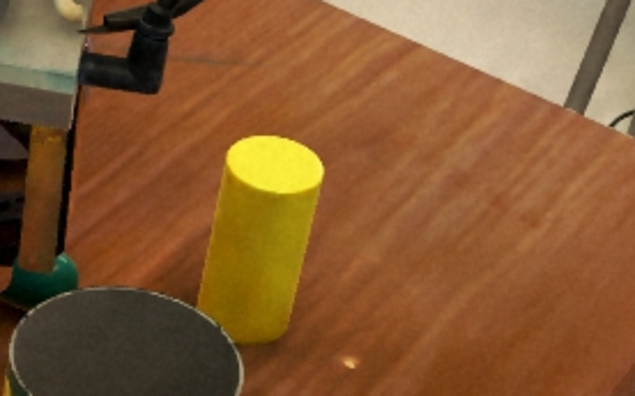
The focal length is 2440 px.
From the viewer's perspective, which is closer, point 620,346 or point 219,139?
point 620,346

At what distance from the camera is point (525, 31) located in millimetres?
2470

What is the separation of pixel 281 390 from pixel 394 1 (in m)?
1.744

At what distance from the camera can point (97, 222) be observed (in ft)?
2.636

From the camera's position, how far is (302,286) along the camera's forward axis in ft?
2.606

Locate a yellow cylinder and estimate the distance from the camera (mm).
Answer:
(270, 169), 739 mm

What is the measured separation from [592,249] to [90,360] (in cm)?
21.3

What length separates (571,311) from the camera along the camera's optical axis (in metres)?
0.809

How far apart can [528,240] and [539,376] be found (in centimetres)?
7.3

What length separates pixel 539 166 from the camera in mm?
876

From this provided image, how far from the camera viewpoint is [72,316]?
2.256 feet

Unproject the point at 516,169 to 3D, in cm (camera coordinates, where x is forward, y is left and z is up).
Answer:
(87.2, -7.1, 1.0)

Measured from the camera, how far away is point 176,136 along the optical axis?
2.793 feet

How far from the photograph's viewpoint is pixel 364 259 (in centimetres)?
81.3

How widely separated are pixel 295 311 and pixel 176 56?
14.8 centimetres

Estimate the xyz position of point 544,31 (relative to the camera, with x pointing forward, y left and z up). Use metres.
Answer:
(2.476, -0.229, 0.169)
